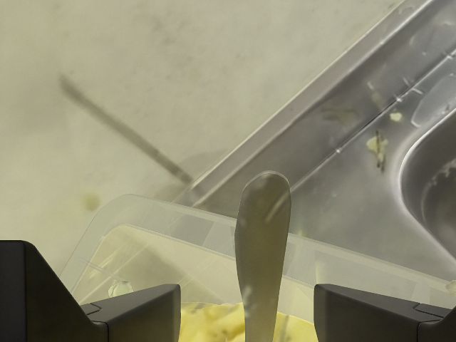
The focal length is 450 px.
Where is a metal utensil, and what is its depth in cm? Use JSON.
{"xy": [261, 303], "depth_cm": 16.2}
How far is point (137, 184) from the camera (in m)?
0.36
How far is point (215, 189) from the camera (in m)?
0.37
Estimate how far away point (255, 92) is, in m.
0.35
